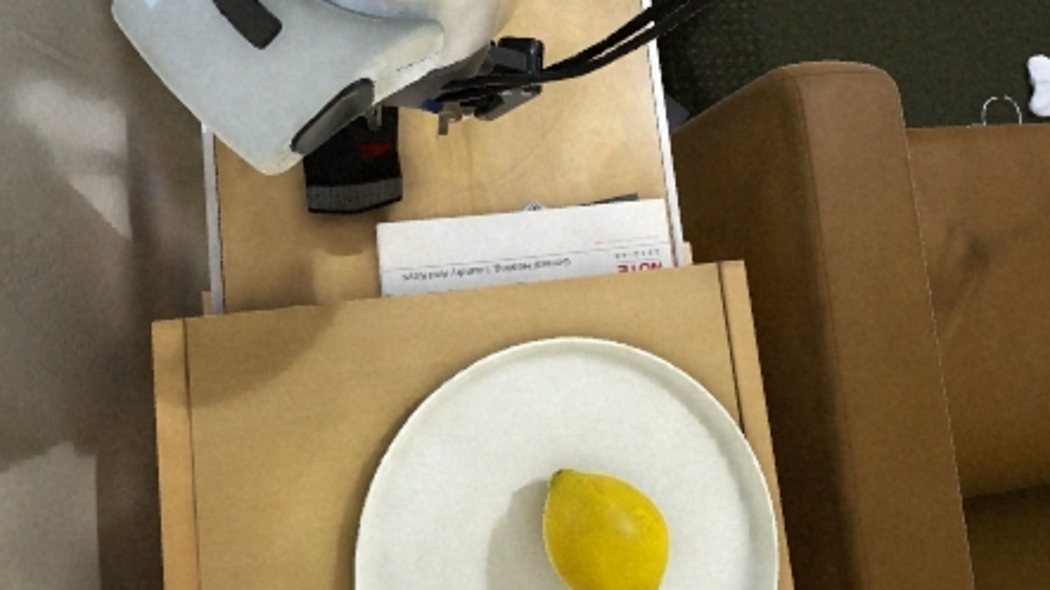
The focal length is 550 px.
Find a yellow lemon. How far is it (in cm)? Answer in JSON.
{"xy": [596, 536], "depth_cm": 28.7}
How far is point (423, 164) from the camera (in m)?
0.41
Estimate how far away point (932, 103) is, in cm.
127.1
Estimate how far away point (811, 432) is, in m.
0.45
